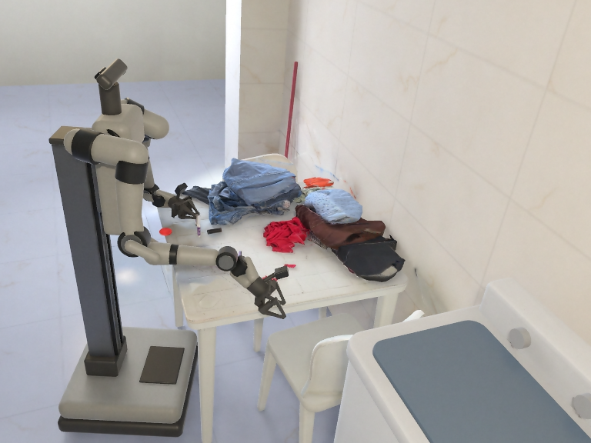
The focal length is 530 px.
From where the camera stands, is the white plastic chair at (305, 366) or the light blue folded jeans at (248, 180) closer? The white plastic chair is nearer the lens.
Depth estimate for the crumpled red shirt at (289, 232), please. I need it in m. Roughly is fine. Roughly 2.2 metres.
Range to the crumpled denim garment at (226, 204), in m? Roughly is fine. Close to 2.3 metres.
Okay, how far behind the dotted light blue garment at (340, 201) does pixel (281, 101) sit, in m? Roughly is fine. Close to 1.1 metres.
